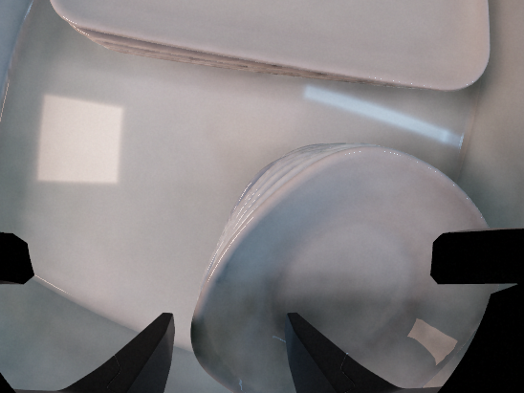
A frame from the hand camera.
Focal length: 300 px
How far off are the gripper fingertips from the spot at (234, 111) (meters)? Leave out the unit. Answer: 0.119
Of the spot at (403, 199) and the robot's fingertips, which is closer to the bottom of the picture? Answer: the robot's fingertips
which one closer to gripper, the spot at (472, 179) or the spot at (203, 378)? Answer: spot at (203, 378)
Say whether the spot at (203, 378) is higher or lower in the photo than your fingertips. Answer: lower
